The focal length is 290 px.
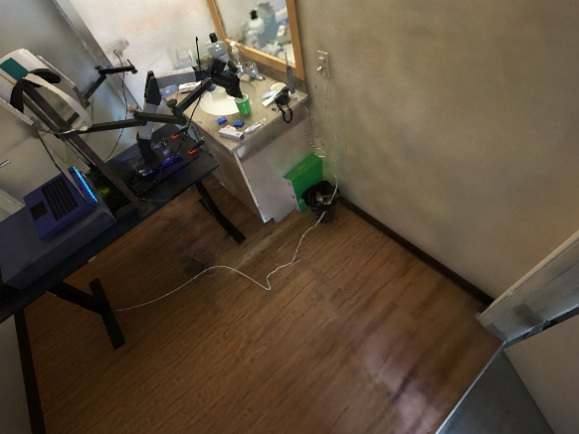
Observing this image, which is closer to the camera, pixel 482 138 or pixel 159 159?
pixel 482 138

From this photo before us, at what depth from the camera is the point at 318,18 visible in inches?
47.24

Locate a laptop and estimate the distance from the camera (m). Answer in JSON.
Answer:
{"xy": [43, 207], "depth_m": 1.319}

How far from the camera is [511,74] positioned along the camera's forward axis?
83.8 centimetres

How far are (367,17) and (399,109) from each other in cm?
37.3

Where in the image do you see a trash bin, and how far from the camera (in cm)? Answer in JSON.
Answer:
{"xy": [326, 197], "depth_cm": 193.5}

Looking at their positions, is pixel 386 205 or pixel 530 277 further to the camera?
pixel 386 205

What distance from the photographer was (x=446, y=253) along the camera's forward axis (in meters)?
1.626

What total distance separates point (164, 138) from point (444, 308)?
186.1 centimetres

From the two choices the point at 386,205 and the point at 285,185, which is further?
the point at 285,185

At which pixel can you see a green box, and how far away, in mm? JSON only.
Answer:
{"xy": [312, 165], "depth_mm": 1878}

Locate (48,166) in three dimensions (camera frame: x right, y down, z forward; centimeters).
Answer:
(-153.7, -32.8, 173.7)

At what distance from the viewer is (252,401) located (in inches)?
61.54

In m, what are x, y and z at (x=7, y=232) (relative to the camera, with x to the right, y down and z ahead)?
(-1.379, 0.073, 1.338)

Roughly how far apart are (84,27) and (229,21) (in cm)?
79.9

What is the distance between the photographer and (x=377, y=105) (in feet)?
4.212

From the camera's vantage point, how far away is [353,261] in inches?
75.08

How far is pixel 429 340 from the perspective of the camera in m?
1.598

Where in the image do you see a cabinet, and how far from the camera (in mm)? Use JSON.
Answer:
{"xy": [258, 209], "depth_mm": 1919}

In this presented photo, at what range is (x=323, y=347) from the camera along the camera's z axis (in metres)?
1.656

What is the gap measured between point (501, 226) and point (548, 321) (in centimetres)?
41.1
